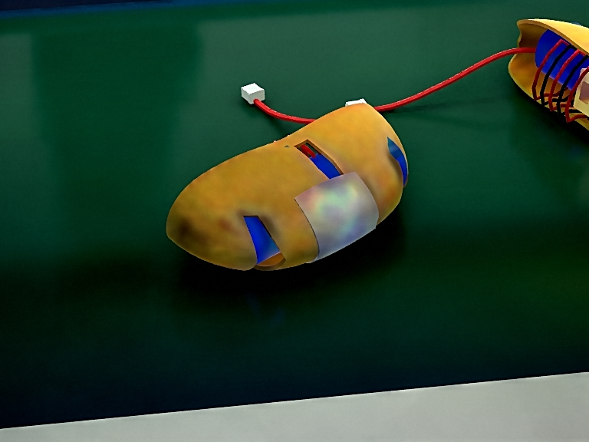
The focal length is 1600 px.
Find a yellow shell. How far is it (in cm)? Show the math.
Position in the image: (251, 206)
Opposite edges: (264, 145), (316, 260)
Apparent size = sqrt((316 - 264)^2 + (260 - 145)^2) = 126 px
Actual size ≈ 4.0 cm
Depth = focal length * actual size / apparent size = 1600 * 4.0 / 126 = 50.8 cm
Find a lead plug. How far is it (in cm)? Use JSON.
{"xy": [254, 88], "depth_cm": 58.7}
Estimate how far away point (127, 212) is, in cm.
52.4
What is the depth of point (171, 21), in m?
0.646
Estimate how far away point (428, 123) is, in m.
0.574
